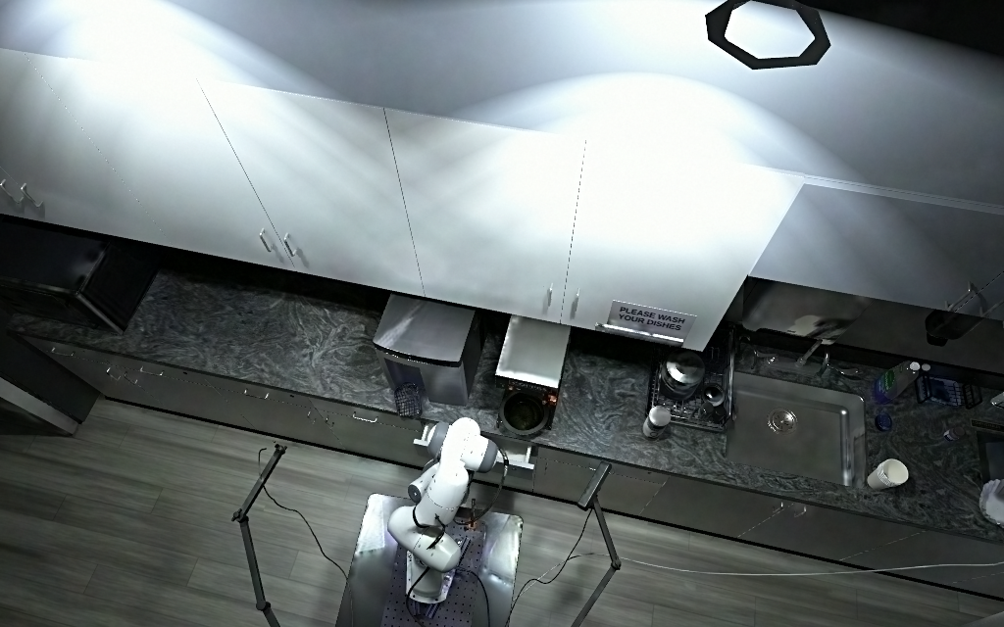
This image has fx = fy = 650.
Q1. What is the direct line distance between the coffee machine at (537,360) and the cupboard at (298,419) (cm)? No need to be exact.
A1. approximately 138cm

Q2. What is the direct line distance between the dish soap bottle at (897,383) and the metallic pot at (683,363) (cm)? No need to be exact.
A2. approximately 81cm

Q3. Compute the real length of the metallic pot at (683,363). I need it in cm. No need to be exact.
A3. approximately 21cm

Q4. the cupboard at (298,419) vs the metallic pot at (683,363), which is further away
A4. the cupboard

Q5. teleop here, will the metallic pot at (683,363) fit between the pads at 20cm open? Yes or no?
A5. yes

